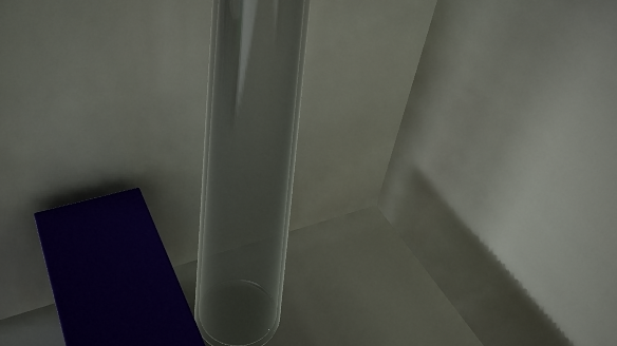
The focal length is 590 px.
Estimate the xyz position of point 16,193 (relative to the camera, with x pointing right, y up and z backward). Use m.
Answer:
(-0.121, -0.009, -0.242)

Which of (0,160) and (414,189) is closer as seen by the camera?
(0,160)

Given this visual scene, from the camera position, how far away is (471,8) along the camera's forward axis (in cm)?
26.2

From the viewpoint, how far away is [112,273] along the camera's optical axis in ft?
0.737

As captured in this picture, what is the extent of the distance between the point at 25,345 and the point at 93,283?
90 mm

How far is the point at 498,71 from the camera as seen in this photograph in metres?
0.257

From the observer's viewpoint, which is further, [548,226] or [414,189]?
[414,189]

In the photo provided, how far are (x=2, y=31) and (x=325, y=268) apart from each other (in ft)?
0.676

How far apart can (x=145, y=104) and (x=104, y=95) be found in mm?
18

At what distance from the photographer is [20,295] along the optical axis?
0.284 meters

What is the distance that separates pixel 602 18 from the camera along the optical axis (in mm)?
208

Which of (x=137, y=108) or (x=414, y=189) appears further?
(x=414, y=189)

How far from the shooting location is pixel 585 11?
213 millimetres

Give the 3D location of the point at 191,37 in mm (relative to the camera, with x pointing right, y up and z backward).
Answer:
(-46, 53, -232)

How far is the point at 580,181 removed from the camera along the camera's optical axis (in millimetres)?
233

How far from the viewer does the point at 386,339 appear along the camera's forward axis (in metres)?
0.308

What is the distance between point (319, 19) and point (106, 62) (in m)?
0.091
